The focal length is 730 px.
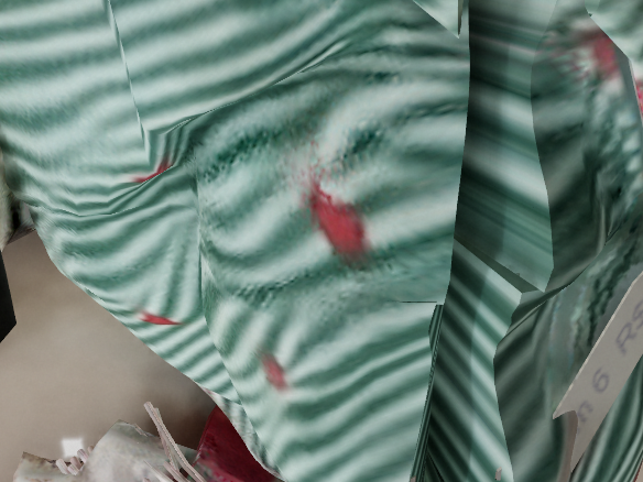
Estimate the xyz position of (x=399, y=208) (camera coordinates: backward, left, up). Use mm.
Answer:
(-128, -14, 6)

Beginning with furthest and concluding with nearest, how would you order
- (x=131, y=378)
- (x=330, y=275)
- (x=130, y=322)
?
(x=131, y=378)
(x=130, y=322)
(x=330, y=275)

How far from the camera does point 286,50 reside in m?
0.114

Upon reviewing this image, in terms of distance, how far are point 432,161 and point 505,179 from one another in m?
0.019

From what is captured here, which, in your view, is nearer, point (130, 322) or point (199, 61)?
point (199, 61)

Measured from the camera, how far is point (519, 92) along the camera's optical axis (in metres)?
0.126

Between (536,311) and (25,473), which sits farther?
(25,473)

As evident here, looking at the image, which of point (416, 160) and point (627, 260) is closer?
point (416, 160)

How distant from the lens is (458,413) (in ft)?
0.549

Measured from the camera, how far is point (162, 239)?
17.0cm

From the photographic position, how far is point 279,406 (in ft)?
0.500

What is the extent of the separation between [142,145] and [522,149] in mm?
69

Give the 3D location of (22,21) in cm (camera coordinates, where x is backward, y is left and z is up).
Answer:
(-12.6, 5.1, 3.7)

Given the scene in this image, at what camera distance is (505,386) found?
144 mm

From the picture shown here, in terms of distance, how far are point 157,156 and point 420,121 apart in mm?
50

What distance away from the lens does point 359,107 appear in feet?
0.426

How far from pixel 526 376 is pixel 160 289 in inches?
3.36

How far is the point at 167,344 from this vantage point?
0.653ft

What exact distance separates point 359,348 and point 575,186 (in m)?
0.049

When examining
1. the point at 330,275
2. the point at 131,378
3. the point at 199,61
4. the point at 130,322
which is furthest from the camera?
the point at 131,378

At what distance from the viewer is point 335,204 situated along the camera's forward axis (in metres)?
0.133

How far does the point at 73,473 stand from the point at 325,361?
0.115 meters

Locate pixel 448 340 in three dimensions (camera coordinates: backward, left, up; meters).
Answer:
(-0.164, -0.029, -0.023)
